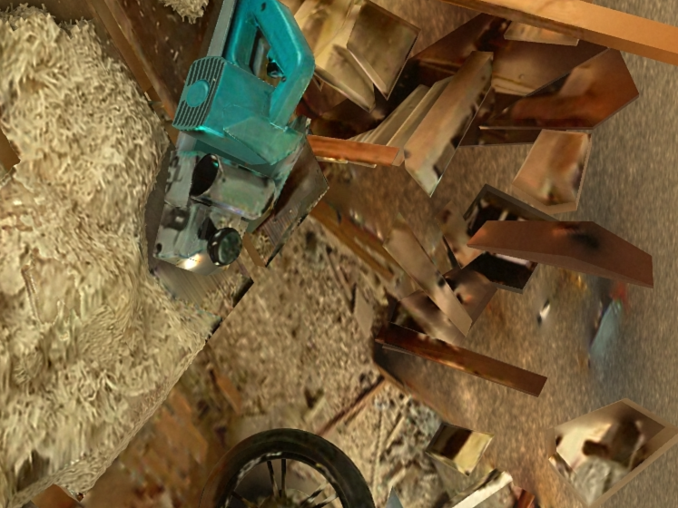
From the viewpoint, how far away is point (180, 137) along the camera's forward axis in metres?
1.131

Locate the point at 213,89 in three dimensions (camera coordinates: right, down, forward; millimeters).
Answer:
(-144, -189, 1032)

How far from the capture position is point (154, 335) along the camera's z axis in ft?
3.693

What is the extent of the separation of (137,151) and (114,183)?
0.165 feet

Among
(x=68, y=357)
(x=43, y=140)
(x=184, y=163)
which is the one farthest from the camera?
(x=184, y=163)

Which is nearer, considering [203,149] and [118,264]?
[118,264]

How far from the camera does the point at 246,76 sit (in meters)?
1.059

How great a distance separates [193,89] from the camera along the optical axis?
1054 mm

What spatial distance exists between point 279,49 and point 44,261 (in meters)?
0.378

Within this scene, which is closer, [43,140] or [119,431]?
[43,140]

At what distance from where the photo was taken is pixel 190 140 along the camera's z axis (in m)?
1.118

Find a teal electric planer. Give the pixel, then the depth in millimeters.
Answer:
(214, 137), 1054 millimeters

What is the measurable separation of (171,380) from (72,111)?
0.375 metres

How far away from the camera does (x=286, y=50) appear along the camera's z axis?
42.87 inches

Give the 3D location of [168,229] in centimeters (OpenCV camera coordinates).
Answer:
(-20.8, -2.9, 109.2)

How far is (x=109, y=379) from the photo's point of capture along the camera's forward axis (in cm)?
107.8

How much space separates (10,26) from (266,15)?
33.6 cm

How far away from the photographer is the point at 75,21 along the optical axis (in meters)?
0.978
